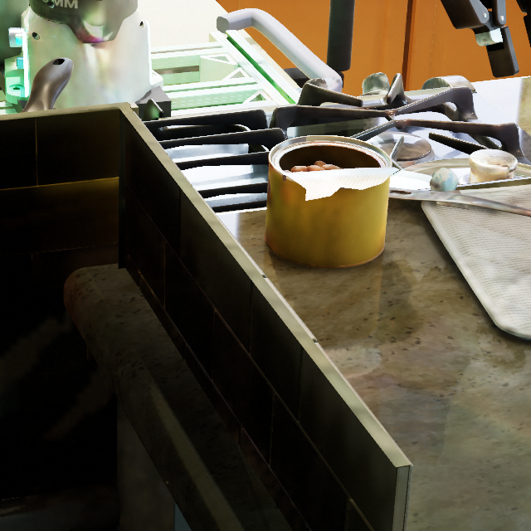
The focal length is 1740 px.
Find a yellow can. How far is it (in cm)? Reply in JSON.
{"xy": [355, 204], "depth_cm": 115.5}
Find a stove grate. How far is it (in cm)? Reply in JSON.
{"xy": [496, 136], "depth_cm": 170.7}
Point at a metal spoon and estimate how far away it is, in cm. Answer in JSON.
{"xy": [469, 200], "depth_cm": 125.4}
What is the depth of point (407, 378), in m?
1.049
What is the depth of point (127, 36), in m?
1.960
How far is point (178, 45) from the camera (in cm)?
231.1
